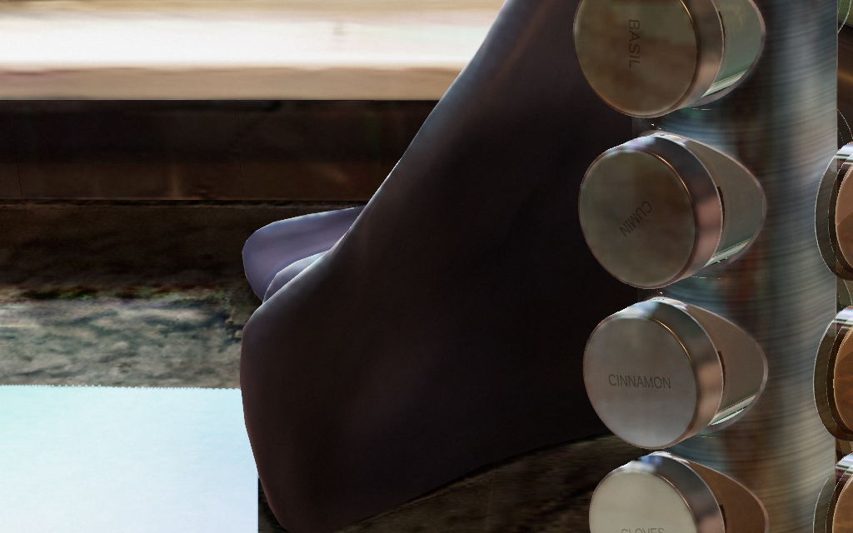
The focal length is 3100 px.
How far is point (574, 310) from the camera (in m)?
1.143
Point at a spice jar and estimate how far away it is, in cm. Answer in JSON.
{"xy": [650, 396], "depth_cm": 94.9}
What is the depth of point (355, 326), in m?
1.094
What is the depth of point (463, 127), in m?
1.108
